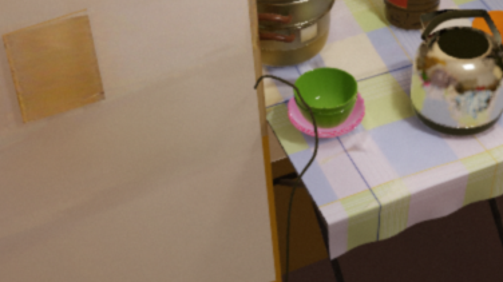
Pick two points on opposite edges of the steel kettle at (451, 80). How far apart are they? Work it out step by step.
Real span ≈ 30.1 cm
Endpoints: (425, 125), (490, 16)
Apparent span = √((490 − 425)² + (125 − 16)²) = 127 px
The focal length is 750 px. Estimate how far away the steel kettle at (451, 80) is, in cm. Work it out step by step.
Distance = focal length × real span / apparent span = 750 × 30.1 / 127 = 177.8 cm
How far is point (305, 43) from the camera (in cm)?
190.9
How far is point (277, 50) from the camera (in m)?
1.91
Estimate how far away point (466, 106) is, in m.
1.69
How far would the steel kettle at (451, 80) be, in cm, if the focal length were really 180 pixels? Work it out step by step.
Distance = focal length × real span / apparent span = 180 × 30.1 / 127 = 42.7 cm
